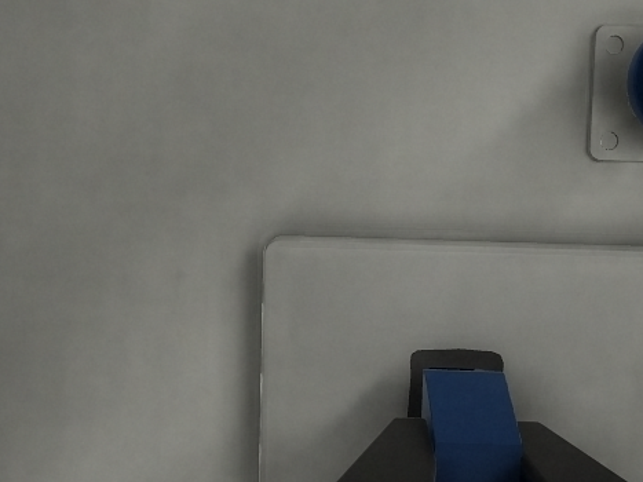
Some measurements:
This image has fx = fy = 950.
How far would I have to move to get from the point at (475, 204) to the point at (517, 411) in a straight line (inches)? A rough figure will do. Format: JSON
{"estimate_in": 1}
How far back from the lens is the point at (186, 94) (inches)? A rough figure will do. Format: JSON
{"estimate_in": 5}
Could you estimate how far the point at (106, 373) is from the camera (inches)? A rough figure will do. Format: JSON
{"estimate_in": 5}
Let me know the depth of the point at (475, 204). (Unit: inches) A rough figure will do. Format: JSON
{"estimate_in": 5}
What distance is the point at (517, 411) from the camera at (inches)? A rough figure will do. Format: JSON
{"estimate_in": 5}
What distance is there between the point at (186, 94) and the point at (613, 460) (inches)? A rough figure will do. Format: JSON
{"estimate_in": 3}
